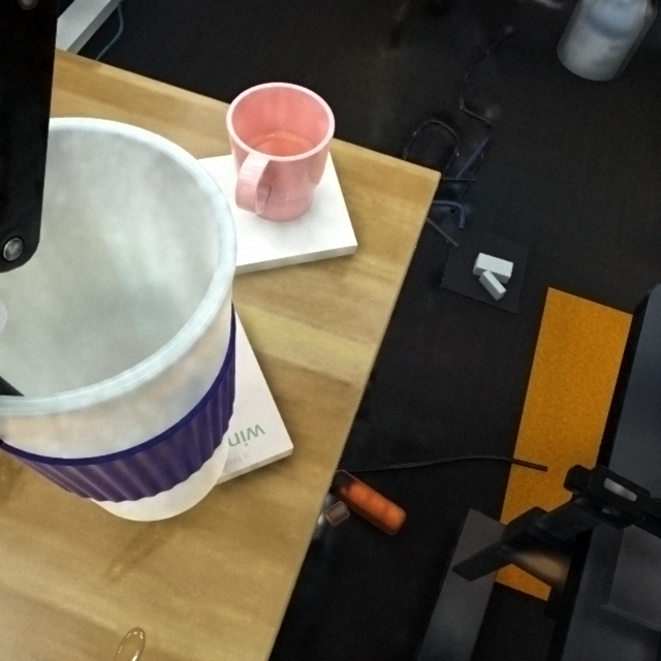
[request] How long is the pink cup seen at (264,151) in actual size? In centimetres, please. Digits only.
[reply] 8
[request] gripper aperture needed for the pink cup seen at (264,151)? In centimetres, please. Digits only.
[reply] 5
